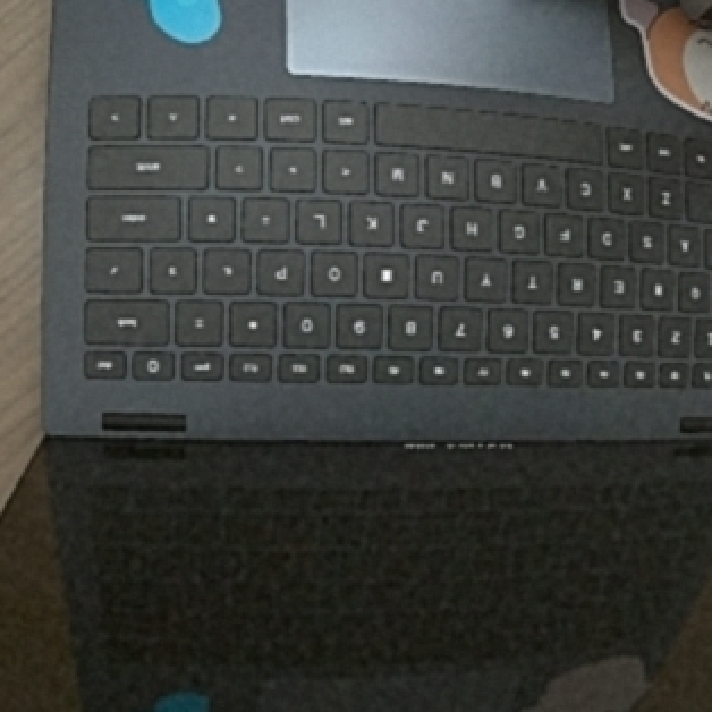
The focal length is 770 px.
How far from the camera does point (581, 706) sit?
14.4 centimetres

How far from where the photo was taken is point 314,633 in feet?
0.535

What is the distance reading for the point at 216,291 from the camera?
263 mm

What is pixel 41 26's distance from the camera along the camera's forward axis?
0.254 m

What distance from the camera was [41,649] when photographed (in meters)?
0.144

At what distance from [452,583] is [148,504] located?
90mm

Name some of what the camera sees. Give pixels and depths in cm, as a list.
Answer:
- laptop (302, 252): 26.8 cm

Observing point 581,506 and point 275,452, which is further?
point 275,452

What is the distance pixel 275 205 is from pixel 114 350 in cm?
7.6

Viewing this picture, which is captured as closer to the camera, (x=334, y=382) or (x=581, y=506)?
(x=581, y=506)

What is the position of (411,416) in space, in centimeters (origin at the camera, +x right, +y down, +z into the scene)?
(2.0, 2.2, 28.0)

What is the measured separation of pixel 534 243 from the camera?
0.929 ft

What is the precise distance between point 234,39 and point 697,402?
230 millimetres

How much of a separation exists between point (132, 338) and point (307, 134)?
0.310 feet

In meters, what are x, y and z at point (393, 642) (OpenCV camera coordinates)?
(0.010, 0.062, 0.162)

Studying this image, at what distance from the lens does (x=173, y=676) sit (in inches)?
5.62

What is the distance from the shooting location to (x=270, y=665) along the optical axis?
5.92 inches
